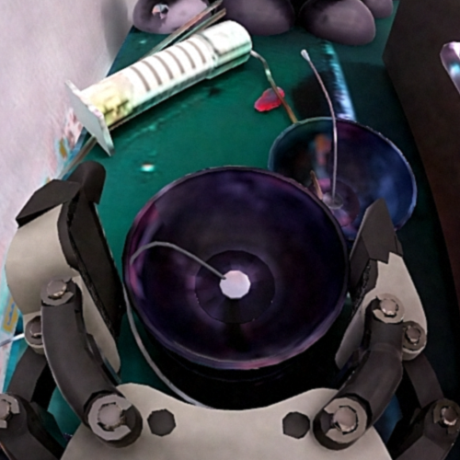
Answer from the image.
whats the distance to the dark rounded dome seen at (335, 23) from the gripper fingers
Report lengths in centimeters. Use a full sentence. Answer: Measured from the fingertips, the dark rounded dome seen at (335, 23) is 24.2 cm away.
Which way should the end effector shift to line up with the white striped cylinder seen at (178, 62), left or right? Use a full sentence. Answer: The lateral correction needed for the white striped cylinder is to the left.
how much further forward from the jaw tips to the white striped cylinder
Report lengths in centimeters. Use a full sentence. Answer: The forward distance from the fingertips along the approach axis to the white striped cylinder is 13.1 cm.
